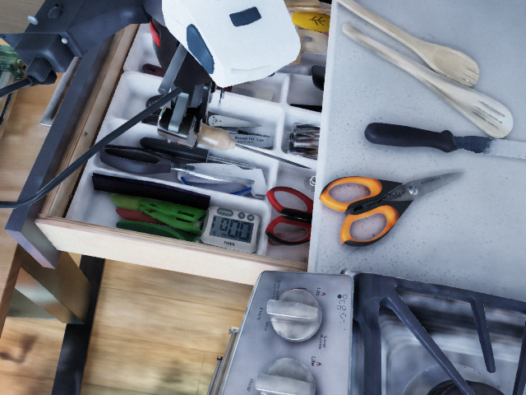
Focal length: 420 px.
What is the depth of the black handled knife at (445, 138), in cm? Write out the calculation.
Actual size ≈ 3.2 cm
Endpoints: (444, 152), (446, 130)
Apparent size = √((446 - 444)² + (152 - 130)²) = 22 px
Depth = focal length × actual size / apparent size = 420 × 3.2 / 22 = 61.1 cm
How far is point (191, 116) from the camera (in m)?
0.367
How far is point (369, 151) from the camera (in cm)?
57.3
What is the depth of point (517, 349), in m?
0.509
